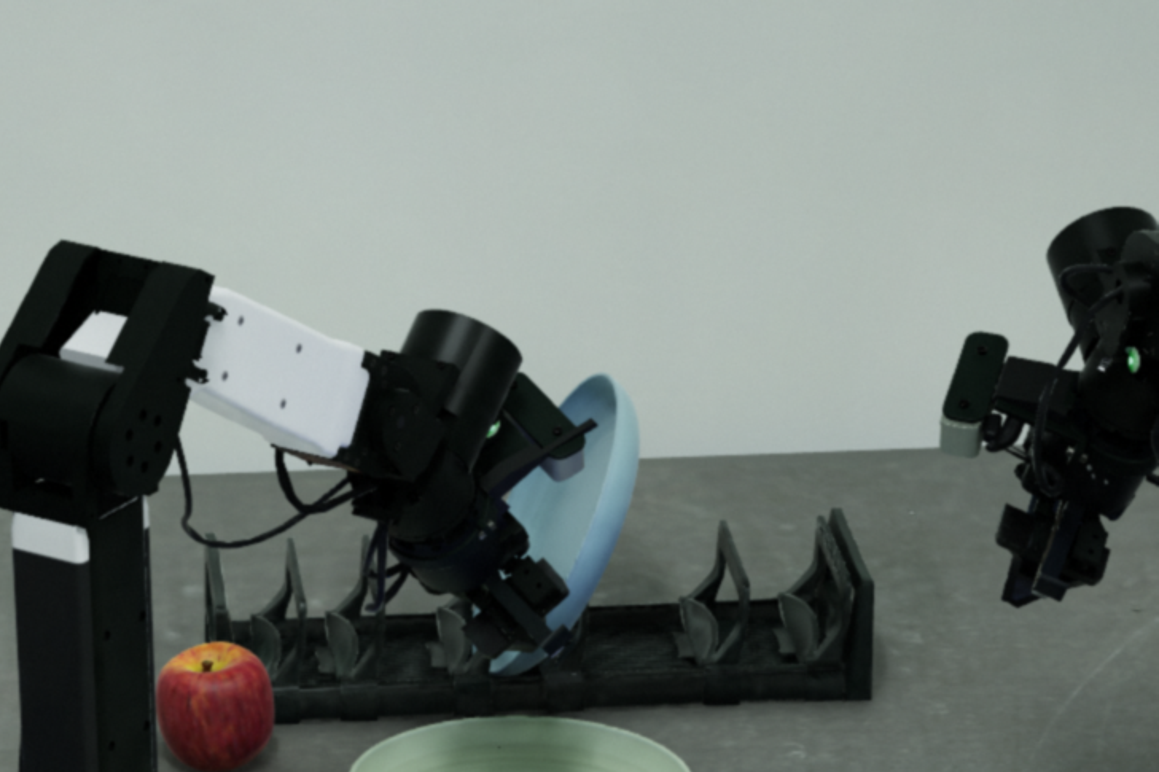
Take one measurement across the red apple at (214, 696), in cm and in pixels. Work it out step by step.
Real size ~ 7.7 cm
Edges: (214, 643), (214, 771)
Size in the image = 771 - 643 = 128 px
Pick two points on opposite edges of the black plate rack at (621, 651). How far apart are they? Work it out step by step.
Real size ~ 40.3 cm
Edges: (205, 630), (874, 603)
Size in the image = sqrt((874 - 205)**2 + (630 - 603)**2) = 670 px
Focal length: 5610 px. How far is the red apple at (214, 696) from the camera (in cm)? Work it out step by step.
Depth = focal length * real size / size in the image = 5610 * 7.7 / 128 = 337.5 cm
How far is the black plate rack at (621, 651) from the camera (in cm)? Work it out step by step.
Depth = focal length * real size / size in the image = 5610 * 40.3 / 670 = 337.4 cm
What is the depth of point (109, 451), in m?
2.71
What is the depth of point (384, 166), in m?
3.65
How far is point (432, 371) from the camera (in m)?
3.00
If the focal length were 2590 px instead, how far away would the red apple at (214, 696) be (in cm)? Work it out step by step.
Depth = focal length * real size / size in the image = 2590 * 7.7 / 128 = 155.8 cm
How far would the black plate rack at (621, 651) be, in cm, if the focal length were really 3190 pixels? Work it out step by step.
Depth = focal length * real size / size in the image = 3190 * 40.3 / 670 = 191.9 cm
